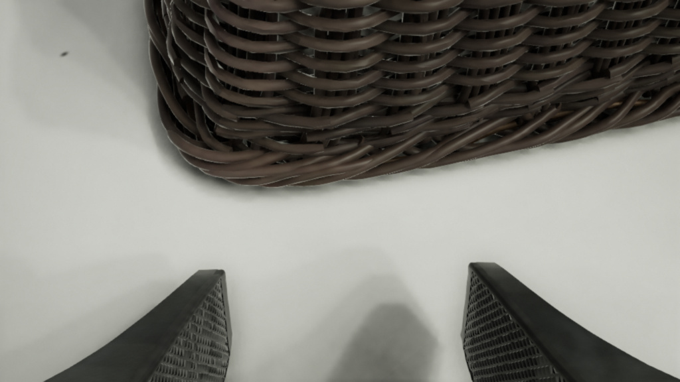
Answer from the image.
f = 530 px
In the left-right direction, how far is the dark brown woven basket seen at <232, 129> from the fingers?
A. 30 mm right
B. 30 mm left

B

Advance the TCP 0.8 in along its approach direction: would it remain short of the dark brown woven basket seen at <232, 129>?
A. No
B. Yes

B

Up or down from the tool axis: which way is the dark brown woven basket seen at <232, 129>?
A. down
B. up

B

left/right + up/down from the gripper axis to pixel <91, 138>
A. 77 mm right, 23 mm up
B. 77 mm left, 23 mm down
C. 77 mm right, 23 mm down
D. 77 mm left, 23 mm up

D

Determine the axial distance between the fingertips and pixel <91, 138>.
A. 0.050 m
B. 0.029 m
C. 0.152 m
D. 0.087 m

A

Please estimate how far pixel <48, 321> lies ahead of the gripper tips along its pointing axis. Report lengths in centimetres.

0.9 cm

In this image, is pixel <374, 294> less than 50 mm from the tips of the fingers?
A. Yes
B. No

A

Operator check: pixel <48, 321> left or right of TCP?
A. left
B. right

A

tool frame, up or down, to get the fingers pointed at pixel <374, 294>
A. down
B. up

A

